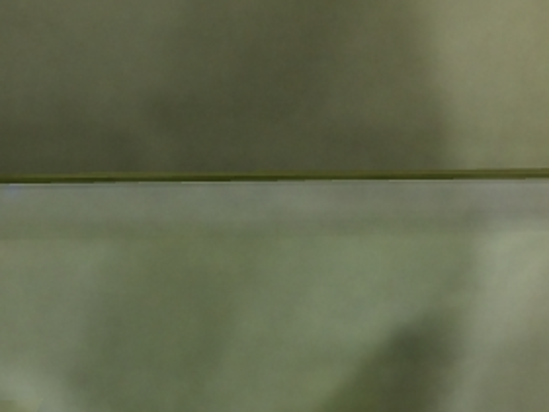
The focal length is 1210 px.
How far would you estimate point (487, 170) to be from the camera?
11.0 centimetres

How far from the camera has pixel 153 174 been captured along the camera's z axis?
10.7cm

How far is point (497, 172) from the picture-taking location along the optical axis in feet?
0.36

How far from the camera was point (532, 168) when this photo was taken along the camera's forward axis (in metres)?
0.11

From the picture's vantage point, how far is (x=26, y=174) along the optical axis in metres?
0.11

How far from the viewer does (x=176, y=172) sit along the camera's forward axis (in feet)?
0.35

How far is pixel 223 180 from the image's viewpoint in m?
0.11

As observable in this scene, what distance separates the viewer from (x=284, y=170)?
109 millimetres
